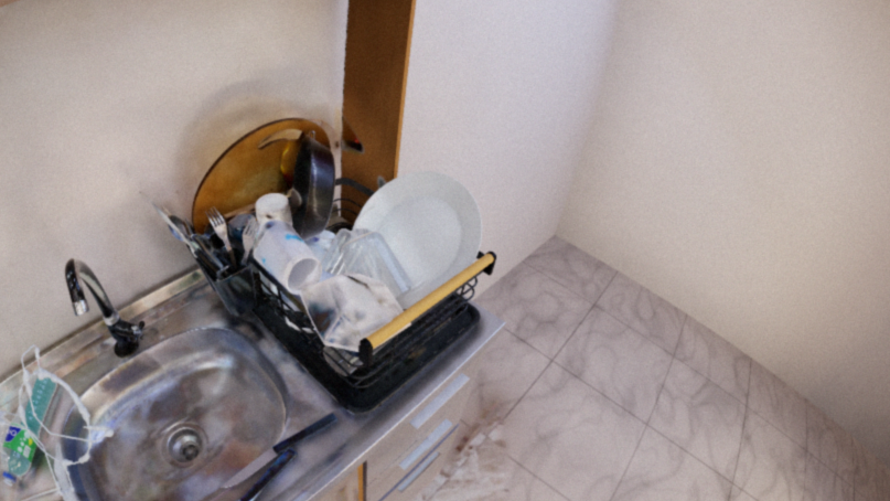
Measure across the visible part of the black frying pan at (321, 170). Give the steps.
True size ~ 15.9 cm
Edge pixels: (307, 239), (318, 142)
Apparent size = sqrt((318 - 307)**2 + (239 - 142)**2) = 98 px
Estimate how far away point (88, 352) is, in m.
0.56
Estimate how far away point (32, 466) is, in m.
0.38
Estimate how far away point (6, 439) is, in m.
0.34
